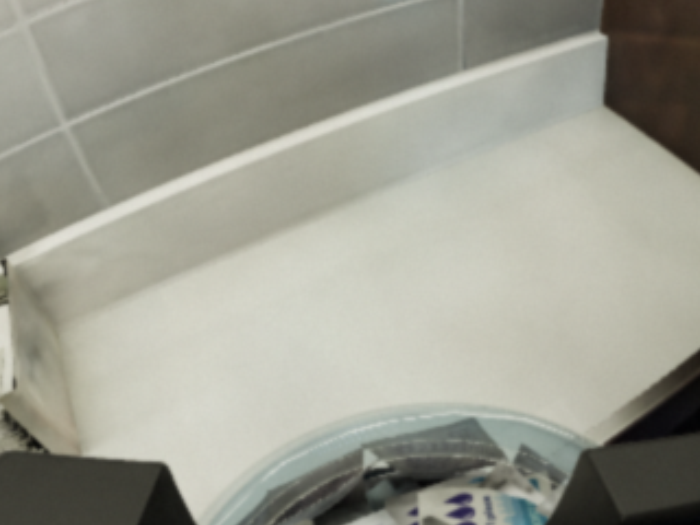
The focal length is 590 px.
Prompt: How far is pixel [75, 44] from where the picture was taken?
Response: 42.4 centimetres

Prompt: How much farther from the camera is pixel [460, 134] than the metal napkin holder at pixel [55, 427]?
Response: 20.9 centimetres

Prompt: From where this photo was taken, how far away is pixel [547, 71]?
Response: 64.6 centimetres

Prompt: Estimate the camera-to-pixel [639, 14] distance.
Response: 58.7 centimetres

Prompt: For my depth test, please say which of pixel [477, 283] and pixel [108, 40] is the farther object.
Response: pixel [477, 283]

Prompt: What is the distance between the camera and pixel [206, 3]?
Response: 45.4 centimetres

